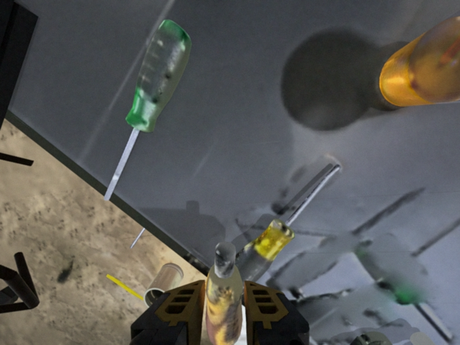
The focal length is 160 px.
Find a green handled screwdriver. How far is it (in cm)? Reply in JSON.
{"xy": [151, 99], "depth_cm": 15.2}
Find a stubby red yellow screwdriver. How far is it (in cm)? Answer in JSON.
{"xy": [221, 288], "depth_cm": 10.4}
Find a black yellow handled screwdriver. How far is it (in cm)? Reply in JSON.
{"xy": [270, 239], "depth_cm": 17.0}
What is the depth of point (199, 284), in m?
0.122
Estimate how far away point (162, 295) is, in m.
0.104
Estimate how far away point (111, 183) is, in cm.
18.7
